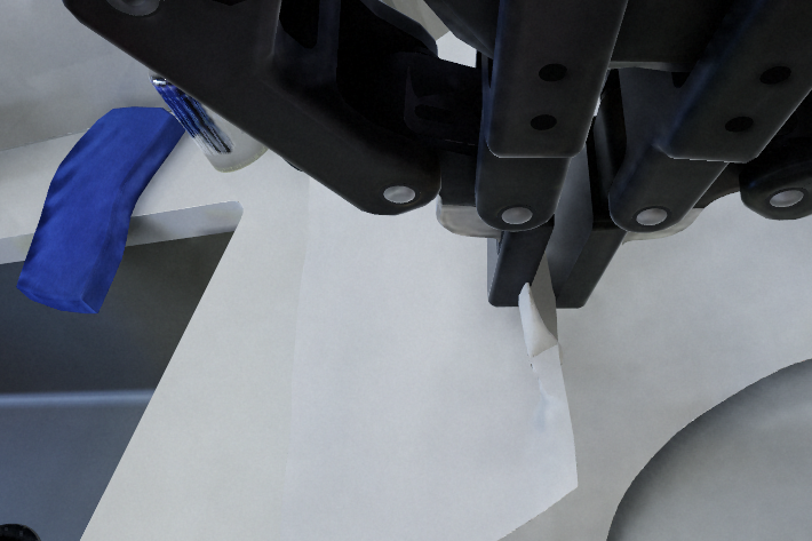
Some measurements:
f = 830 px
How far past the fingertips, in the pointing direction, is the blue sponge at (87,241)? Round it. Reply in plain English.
Looks like 0.22 metres.

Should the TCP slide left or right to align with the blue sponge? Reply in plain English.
Should be left.

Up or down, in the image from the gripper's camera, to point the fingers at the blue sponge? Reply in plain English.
It's up.

